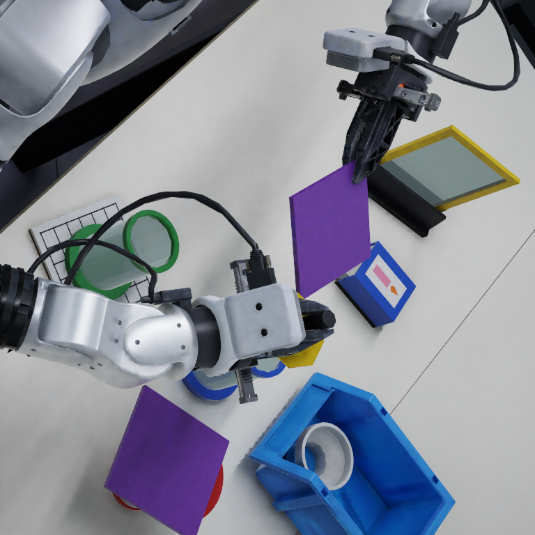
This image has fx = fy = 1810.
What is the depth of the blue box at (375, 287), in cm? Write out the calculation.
Real size ≈ 6.2 cm
Endpoints: (354, 306), (400, 267)
Size in pixels = √((400 − 354)² + (306 − 267)²) = 60 px
Distance = focal length × real size / size in pixels = 1810 × 6.2 / 60 = 187.0 cm
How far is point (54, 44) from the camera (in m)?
1.25
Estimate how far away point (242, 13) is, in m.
1.83
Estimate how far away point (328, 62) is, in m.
1.52
